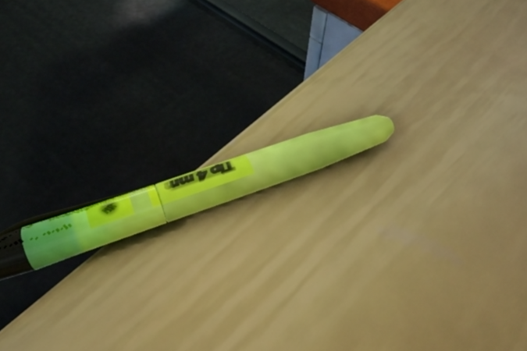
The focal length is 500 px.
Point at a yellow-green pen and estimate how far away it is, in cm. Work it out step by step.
Location: (208, 193)
Opposite edges: (160, 203), (393, 126)
Apparent size = sqrt((393 - 160)^2 + (203 - 126)^2) = 245 px
Physical size: about 8.2 cm
Depth = focal length * physical size / apparent size = 500 * 8.2 / 245 = 16.7 cm
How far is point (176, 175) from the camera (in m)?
1.01
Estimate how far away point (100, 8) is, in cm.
131.8
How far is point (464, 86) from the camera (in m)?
0.20
